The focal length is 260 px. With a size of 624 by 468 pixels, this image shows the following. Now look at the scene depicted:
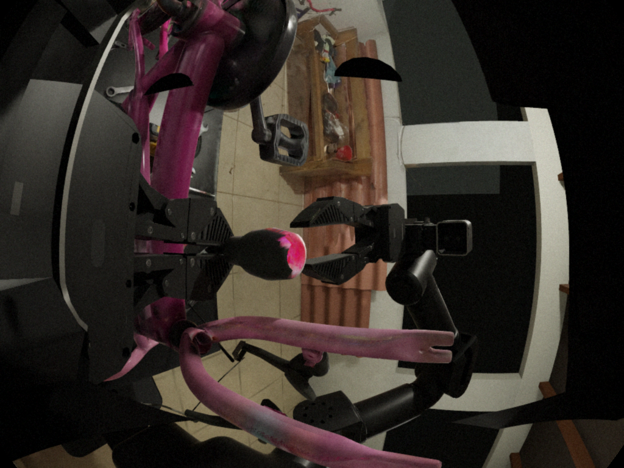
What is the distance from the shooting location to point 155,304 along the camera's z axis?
0.826 ft

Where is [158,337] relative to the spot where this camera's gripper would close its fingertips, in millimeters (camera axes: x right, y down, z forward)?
(-113, 112, 56)

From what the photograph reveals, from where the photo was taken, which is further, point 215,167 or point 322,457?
point 215,167

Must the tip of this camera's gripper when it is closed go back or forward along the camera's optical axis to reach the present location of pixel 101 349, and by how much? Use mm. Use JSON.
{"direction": "back", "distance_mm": 151}

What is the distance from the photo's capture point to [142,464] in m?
0.25

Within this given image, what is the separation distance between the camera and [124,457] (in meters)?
0.25

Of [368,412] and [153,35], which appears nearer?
[368,412]

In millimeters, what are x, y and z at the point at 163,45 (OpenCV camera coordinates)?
(-246, -313, 301)

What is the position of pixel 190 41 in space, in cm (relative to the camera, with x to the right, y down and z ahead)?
(-12.5, -19.8, 19.5)

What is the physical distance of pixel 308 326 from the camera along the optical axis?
23.3cm

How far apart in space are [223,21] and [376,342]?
344 millimetres

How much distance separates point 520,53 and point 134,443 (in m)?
0.60

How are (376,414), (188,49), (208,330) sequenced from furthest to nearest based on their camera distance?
1. (376,414)
2. (208,330)
3. (188,49)

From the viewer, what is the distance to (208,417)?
20.0 centimetres

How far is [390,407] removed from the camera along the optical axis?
1.343 ft

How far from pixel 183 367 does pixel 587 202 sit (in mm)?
274

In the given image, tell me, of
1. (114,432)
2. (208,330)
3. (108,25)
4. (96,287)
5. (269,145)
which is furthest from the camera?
(114,432)

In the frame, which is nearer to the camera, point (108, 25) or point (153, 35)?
point (108, 25)

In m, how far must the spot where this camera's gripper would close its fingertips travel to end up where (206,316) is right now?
0.56

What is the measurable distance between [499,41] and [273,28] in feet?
0.94

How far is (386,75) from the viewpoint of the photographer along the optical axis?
0.060 ft

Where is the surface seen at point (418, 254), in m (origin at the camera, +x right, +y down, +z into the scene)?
(0.183, 0.035, 0.422)

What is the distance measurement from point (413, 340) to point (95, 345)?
0.21 meters

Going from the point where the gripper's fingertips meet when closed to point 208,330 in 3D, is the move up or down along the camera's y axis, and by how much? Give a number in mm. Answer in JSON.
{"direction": "down", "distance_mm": 94}

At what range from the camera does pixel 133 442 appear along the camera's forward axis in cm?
29.2

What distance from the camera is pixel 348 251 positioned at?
312 millimetres

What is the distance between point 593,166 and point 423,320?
0.52 metres
